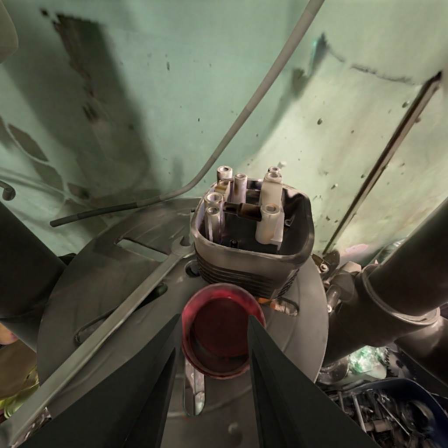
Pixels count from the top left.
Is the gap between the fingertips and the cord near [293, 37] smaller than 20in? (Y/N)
Y
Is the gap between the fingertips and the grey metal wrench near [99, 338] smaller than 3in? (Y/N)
N
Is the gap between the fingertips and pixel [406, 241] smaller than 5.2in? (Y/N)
N
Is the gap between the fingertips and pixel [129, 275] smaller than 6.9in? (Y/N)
Y
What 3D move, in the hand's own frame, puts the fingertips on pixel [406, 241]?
right 9.8in / down 0.6in / forward 5.8in
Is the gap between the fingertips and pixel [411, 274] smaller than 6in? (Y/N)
N
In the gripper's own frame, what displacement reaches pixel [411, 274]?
right 9.7in / down 2.1in / forward 5.0in
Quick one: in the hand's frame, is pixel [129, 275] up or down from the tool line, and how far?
down 1.2in
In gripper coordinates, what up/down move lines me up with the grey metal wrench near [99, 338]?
down 2.0in
